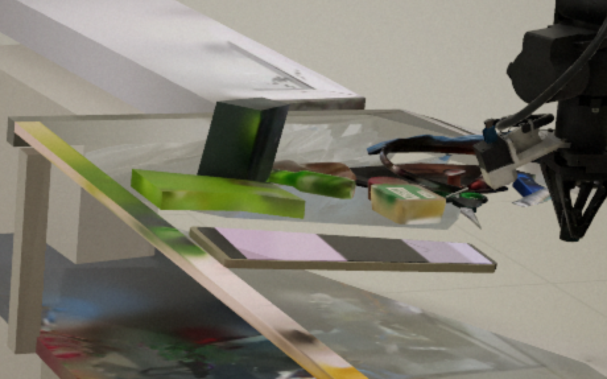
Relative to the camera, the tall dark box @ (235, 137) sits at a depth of 2.50 meters.
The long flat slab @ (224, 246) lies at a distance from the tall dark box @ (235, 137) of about 0.23 meters.
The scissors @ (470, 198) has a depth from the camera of 2.57 meters.
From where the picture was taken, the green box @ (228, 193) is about 2.46 meters away.
